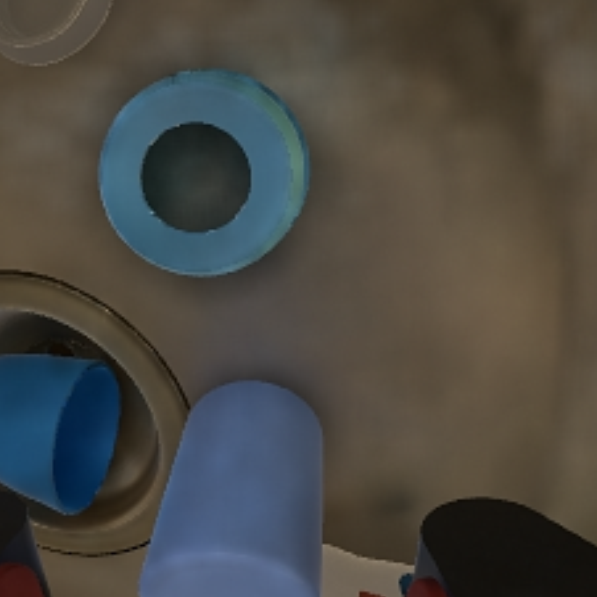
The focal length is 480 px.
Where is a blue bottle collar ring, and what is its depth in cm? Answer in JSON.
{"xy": [281, 191], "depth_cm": 9.6}
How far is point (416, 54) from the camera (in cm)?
10.4
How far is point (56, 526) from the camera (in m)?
0.162
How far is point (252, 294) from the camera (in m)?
0.128
